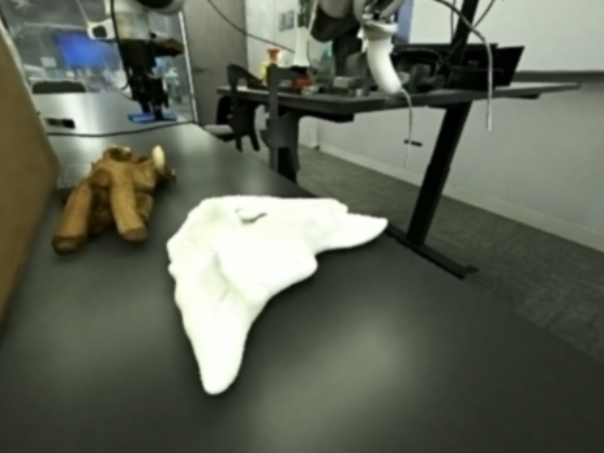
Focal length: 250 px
### At what distance from the camera does the brown toy at [119, 174] appear (millimetres)? Answer in a sentence.
Along the camera's viewing axis, the brown toy at [119, 174] is 282 millimeters out.

### Given the spot at [140, 172] and the spot at [317, 246], return the one closer to the camera. Answer in a sentence.
When the spot at [140, 172] and the spot at [317, 246] are compared by distance to the camera, the closer is the spot at [317, 246].

### How far back from the lens is the spot at [29, 367] (millimetres)? Answer in a sentence.
The distance between the lens and the spot at [29, 367] is 163 millimeters.

### Which is farther from the spot the photo was taken from, the spot at [543, 280] or the spot at [512, 422]? Answer in a sentence.
Comparing the spot at [543, 280] with the spot at [512, 422], the object at greater depth is the spot at [543, 280].

### Tell me the distance from the viewpoint to the spot at [165, 298]. Give it in millimetres. Answer in a sentence.
The z-distance from the camera to the spot at [165, 298] is 222 millimeters.

### what is distance between the spot at [29, 367] and the brown toy at [119, 174]
Give it in millimetres. Answer in a sentence.
The distance separating the spot at [29, 367] and the brown toy at [119, 174] is roughly 205 millimeters.

### If you measured straight from the spot at [543, 280] to the spot at [140, 172] with a ruler, what would you get (millimetres)? Answer in a sentence.
A string stretched from the spot at [543, 280] to the spot at [140, 172] would measure 1795 millimeters.

